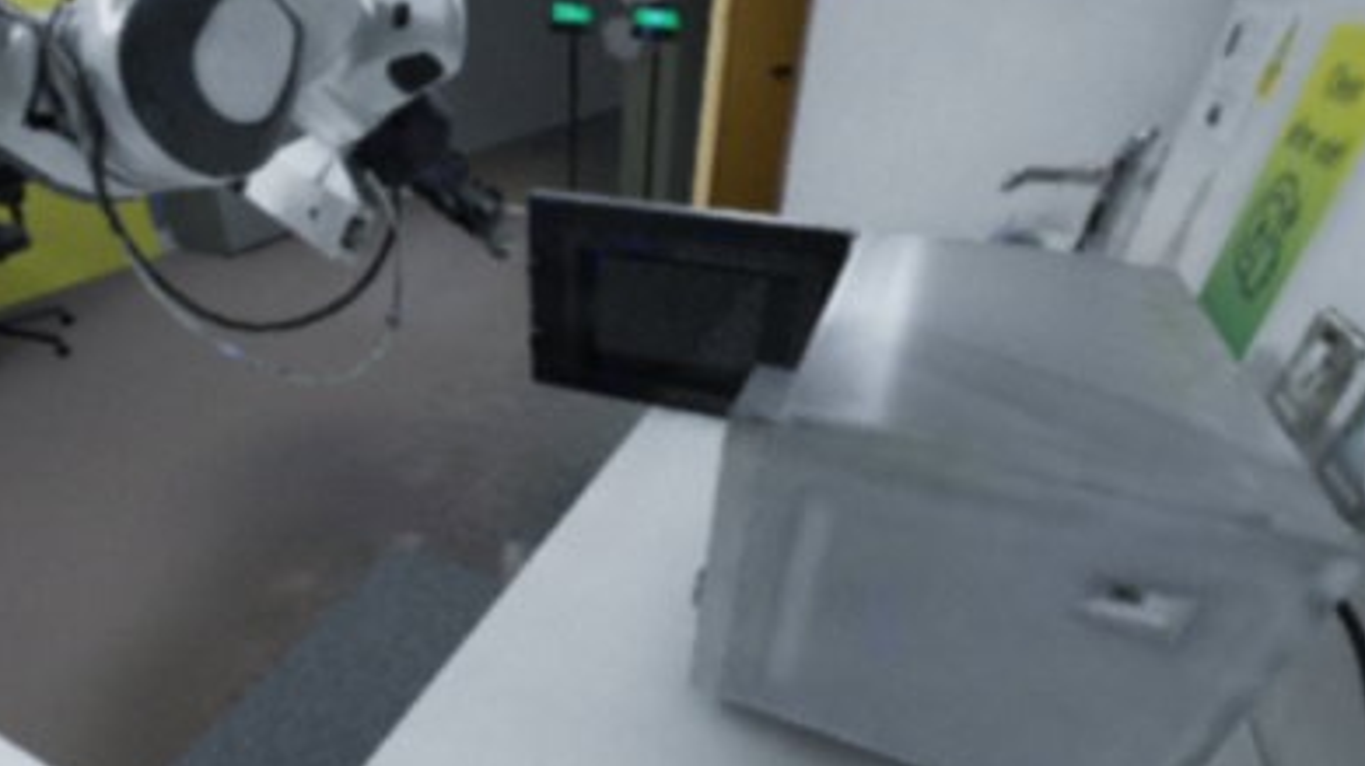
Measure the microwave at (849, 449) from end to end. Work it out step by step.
True size ≈ 75.4 cm
Endpoints: (528, 338), (1326, 615)
Size in the image = sqrt((1326 - 528)^2 + (615 - 338)^2) = 845 px
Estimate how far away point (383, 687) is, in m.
1.685
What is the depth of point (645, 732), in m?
0.542
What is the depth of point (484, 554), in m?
2.071
